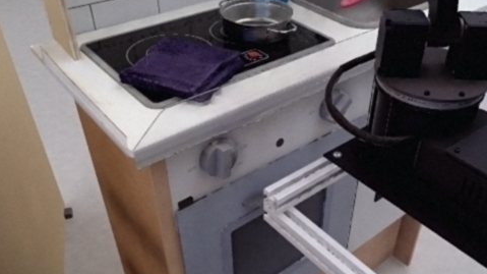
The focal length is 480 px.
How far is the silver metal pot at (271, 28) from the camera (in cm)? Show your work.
True span ≈ 8.7 cm
Edge pixels: (222, 20), (289, 20)
Span in pixels = 289 - 222 = 67 px
Depth = focal length * true span / span in pixels = 480 * 8.7 / 67 = 62.3 cm
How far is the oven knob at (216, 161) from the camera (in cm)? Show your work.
True span ≈ 4.7 cm
Edge pixels: (211, 176), (226, 137)
Span in pixels = sqrt((226 - 211)^2 + (176 - 137)^2) = 42 px
Depth = focal length * true span / span in pixels = 480 * 4.7 / 42 = 53.7 cm
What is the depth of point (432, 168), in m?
0.400
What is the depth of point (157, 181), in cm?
51.1
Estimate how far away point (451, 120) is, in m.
0.403
